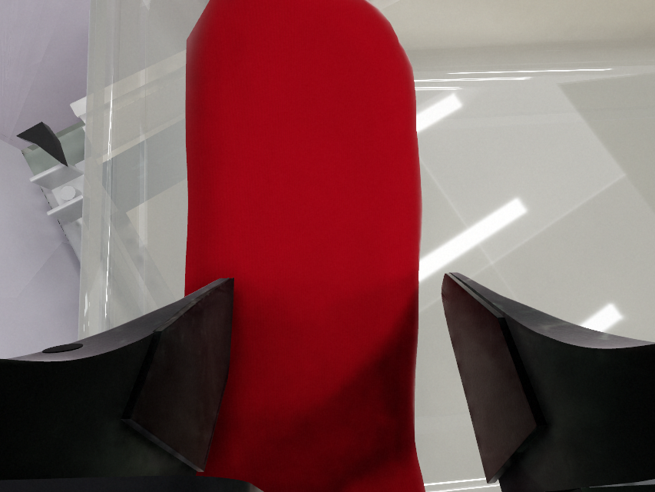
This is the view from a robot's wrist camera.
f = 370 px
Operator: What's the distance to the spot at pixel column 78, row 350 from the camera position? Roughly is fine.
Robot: Roughly 3 in
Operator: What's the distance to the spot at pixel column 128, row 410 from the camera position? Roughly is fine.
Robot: Roughly 3 in
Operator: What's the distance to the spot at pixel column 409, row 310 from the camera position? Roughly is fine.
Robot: Roughly 6 in
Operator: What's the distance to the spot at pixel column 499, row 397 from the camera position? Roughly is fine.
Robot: Roughly 4 in
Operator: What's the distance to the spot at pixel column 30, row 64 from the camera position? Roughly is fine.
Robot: Roughly 10 in
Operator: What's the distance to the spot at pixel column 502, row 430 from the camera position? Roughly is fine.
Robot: Roughly 4 in
